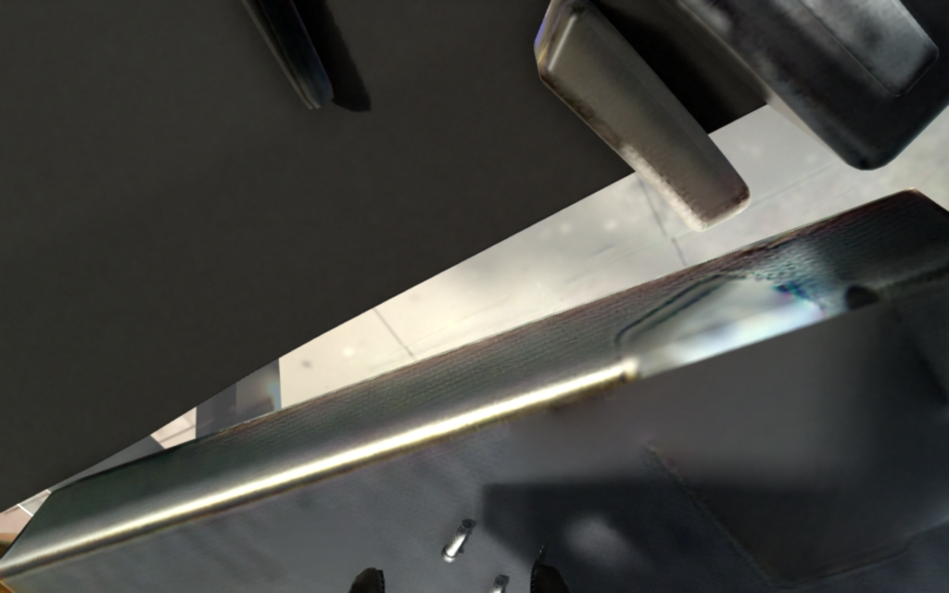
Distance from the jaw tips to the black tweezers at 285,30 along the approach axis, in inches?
About 1.6 in
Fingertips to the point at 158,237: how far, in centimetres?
About 8.9 cm
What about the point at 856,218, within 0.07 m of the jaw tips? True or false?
False
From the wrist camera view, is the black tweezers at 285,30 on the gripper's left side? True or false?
True
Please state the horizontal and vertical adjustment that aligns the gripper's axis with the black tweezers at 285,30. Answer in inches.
1.1 in left and 3.0 in up
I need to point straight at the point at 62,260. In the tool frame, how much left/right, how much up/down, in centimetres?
8.4 cm left and 3.1 cm up
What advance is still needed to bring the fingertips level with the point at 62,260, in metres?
About 0.053 m
